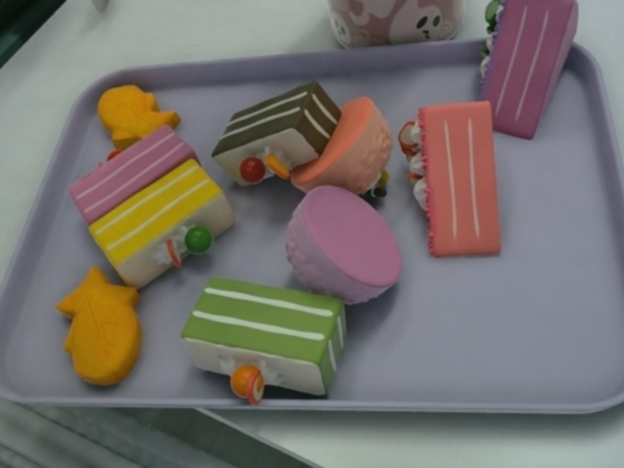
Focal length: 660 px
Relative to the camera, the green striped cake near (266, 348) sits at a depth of 11in.
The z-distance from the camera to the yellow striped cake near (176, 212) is 13in.
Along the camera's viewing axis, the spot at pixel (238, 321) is 11in out.
